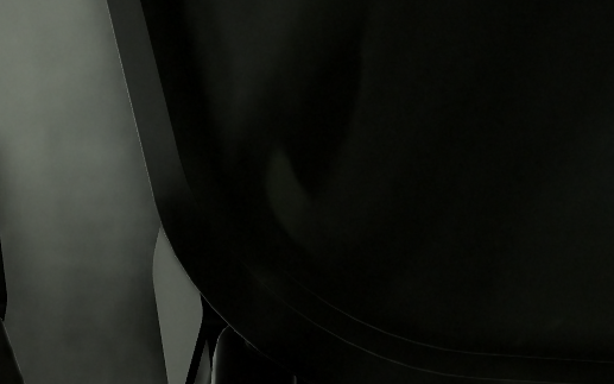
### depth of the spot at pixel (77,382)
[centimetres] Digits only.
55.5

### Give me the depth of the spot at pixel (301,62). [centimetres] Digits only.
49.0

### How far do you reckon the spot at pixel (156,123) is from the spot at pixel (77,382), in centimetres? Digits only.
5.3

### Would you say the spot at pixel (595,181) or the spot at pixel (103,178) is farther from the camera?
spot at pixel (103,178)

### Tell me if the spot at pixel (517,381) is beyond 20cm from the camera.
Yes

